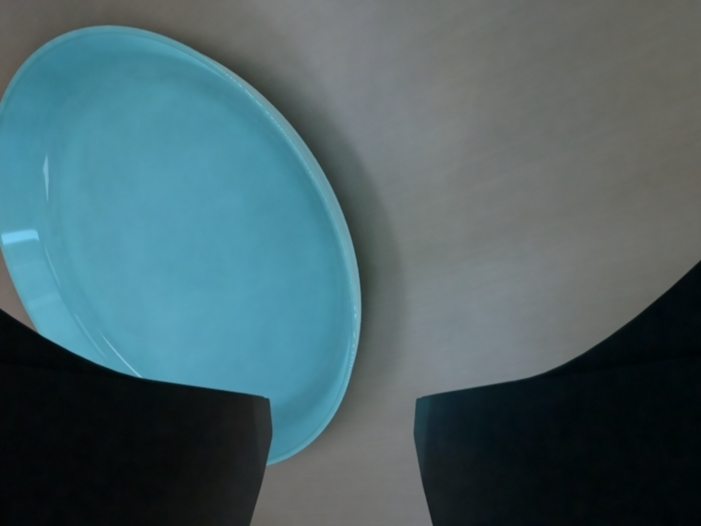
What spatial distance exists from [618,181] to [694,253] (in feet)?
0.09

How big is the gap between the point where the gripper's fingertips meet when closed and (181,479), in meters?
0.06

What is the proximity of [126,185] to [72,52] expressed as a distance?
5.2cm

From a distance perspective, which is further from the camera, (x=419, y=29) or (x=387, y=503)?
(x=387, y=503)

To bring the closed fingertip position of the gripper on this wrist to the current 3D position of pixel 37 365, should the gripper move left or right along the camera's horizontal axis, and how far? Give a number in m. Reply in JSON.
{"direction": "left", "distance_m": 0.021}

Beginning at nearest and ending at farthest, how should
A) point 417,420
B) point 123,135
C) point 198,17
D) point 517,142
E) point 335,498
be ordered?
point 417,420 → point 517,142 → point 198,17 → point 123,135 → point 335,498

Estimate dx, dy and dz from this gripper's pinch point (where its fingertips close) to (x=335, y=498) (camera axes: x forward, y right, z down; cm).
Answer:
(10.0, -0.5, 7.6)

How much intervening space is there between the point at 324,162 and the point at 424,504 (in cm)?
14.9

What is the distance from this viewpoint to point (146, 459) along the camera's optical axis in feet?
0.14

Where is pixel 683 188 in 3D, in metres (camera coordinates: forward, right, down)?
(0.110, 0.087, -0.020)

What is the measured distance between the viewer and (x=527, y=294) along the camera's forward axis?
0.14 metres

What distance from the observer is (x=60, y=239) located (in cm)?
21.3

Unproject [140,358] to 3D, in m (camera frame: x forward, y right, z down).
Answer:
(0.220, -0.109, 0.050)

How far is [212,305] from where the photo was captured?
18.6 cm

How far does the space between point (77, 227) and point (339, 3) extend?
163 millimetres

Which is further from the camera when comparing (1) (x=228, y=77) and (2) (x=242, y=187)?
(2) (x=242, y=187)

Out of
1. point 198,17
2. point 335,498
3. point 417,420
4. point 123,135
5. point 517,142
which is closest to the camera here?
point 417,420

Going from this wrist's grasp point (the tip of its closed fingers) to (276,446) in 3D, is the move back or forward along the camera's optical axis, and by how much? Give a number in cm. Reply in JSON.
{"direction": "forward", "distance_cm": 7.8}

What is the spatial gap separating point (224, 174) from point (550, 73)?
11.3 centimetres

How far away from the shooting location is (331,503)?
0.20m

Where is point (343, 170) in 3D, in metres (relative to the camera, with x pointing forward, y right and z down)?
(0.145, -0.002, -0.032)

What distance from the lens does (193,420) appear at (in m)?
0.06

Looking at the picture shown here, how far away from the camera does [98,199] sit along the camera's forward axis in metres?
0.19

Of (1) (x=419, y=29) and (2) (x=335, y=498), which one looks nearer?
(1) (x=419, y=29)

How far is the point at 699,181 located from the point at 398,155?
3.17 inches

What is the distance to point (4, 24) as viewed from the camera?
0.18 metres

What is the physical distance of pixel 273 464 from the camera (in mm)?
212
